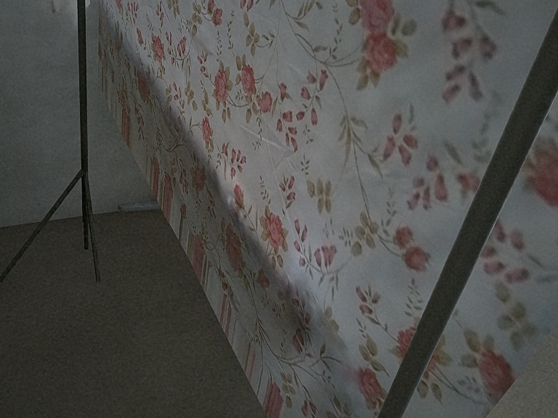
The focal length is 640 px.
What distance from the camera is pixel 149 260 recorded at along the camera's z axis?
87.83 inches

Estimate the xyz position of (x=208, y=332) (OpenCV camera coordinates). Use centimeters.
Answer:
(-22.3, 39.4, 201.7)

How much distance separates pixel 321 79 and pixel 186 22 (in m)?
0.478

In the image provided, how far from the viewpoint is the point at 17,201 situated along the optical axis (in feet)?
7.233

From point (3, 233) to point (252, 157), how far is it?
4.935ft

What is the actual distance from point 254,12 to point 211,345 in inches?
49.32

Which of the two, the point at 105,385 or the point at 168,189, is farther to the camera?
the point at 105,385

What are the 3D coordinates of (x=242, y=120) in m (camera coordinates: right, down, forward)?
(-0.062, -0.148, 1.065)

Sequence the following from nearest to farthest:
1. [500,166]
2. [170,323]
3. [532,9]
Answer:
[500,166] < [532,9] < [170,323]

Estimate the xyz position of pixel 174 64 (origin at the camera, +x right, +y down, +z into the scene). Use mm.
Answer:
(-219, -300, 1315)

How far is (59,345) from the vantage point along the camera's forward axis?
6.158 feet

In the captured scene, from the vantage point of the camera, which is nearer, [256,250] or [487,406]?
[487,406]

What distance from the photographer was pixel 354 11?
2.495ft

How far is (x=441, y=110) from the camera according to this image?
65.2cm

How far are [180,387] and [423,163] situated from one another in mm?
1359

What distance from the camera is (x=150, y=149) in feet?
5.124

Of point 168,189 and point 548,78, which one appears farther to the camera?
point 168,189

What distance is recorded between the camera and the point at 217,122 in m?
1.159

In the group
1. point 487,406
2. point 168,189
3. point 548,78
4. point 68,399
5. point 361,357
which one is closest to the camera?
point 548,78

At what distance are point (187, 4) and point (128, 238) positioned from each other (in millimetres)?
1274

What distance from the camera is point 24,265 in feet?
6.923

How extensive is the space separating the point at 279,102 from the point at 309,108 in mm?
86

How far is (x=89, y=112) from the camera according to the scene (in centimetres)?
212.4
